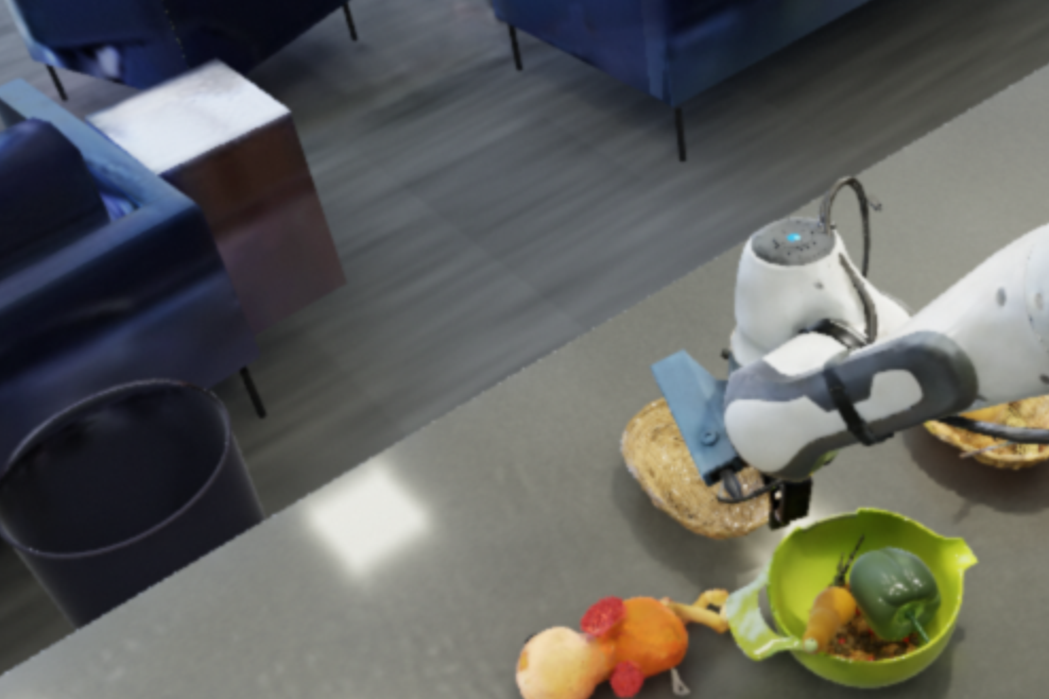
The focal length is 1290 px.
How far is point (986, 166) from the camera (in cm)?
186.8
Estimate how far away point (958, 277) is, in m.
1.692
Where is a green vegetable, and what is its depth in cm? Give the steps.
Location: (888, 598)
Edges: (888, 641), (899, 550)
Apparent size = √((899 - 888)² + (641 - 550)²) = 92 px
Actual size ≈ 8.8 cm
Depth = focal length × actual size / apparent size = 1290 × 8.8 / 92 = 123.4 cm
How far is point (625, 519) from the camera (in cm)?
144.6
